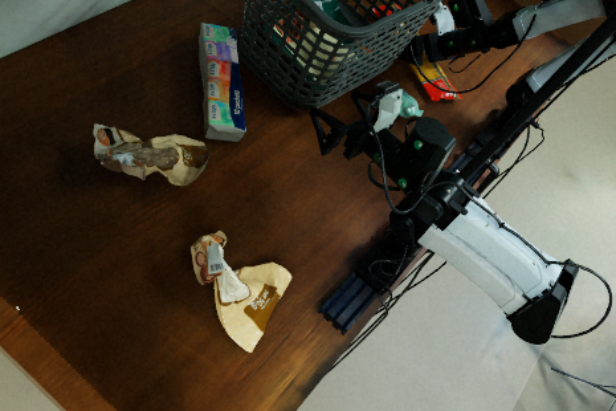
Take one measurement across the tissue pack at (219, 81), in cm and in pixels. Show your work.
True size ≈ 7.4 cm
Edge pixels: (202, 83), (240, 80)
Size in the image = √((240 - 202)² + (83 - 80)²) = 38 px
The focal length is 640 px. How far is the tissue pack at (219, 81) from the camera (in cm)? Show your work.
Distance from the camera = focal length · true size / size in the image = 640 · 7.4 / 38 = 124.6 cm
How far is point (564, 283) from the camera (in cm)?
103.8
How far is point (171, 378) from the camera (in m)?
0.945
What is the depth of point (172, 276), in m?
1.036
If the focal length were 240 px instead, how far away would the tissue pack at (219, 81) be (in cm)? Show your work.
Distance from the camera = focal length · true size / size in the image = 240 · 7.4 / 38 = 46.7 cm
